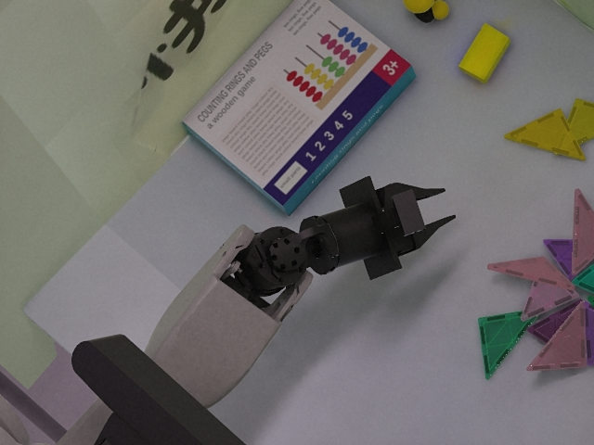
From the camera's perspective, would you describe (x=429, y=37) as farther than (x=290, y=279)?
Yes

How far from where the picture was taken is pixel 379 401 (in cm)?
259.9

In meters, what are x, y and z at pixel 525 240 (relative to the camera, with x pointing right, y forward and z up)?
(0.255, 2.629, -0.020)

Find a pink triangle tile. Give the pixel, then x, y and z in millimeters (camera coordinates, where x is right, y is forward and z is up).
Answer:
(586,223), at (317, 2584, -2)

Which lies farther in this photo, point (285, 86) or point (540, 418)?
point (285, 86)

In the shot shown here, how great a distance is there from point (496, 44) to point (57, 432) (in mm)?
805

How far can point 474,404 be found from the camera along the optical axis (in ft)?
8.44

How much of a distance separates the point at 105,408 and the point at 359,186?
0.61m

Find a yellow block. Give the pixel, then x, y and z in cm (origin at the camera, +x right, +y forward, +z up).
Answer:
[486, 57], at (21.8, 270.4, 19.0)

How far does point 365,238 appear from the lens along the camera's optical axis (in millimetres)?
2442

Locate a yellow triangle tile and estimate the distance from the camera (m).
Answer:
[539, 134], 2.663 m

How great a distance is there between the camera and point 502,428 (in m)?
2.56

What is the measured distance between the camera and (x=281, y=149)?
106.21 inches

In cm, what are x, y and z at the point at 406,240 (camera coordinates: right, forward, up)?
(11.4, 245.5, -1.9)

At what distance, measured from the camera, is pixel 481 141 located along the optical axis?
268.4cm

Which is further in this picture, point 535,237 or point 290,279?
point 535,237

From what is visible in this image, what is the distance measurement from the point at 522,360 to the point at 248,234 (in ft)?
1.22

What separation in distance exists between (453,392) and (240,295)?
28.3 centimetres

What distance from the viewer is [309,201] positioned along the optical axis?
270.5 cm

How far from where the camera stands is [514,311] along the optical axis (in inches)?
102.42
